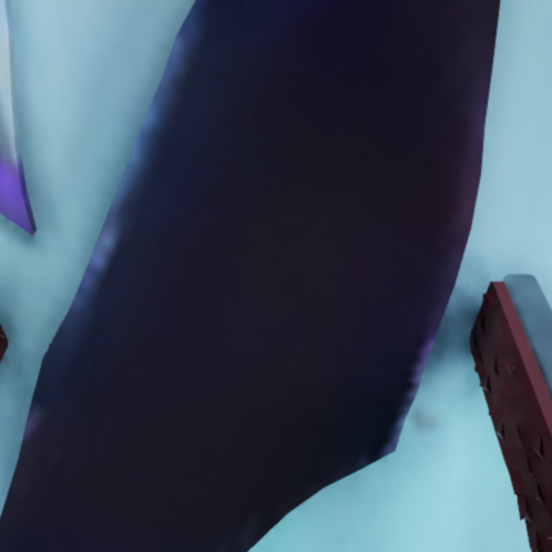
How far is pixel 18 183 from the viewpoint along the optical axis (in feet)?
0.312

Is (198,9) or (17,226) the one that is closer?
(198,9)

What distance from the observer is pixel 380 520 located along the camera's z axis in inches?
4.66

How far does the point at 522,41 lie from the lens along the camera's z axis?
9.2 cm

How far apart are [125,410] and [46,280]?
33 millimetres

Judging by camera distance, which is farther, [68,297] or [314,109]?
[68,297]

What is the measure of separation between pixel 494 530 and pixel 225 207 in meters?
0.090

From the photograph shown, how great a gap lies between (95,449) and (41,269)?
0.118ft

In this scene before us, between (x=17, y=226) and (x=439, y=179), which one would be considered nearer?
(x=439, y=179)

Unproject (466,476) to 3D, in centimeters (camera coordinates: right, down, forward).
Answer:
(3.8, 4.0, 11.5)

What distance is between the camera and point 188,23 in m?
0.076

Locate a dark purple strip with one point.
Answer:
(308,88)

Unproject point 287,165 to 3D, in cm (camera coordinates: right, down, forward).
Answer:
(0.2, -1.6, 8.0)

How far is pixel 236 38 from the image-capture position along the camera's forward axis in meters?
0.076

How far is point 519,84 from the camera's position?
0.094 meters

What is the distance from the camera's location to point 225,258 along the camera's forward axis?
84 mm

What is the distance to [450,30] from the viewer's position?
0.235 ft

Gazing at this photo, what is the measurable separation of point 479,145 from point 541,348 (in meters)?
0.032
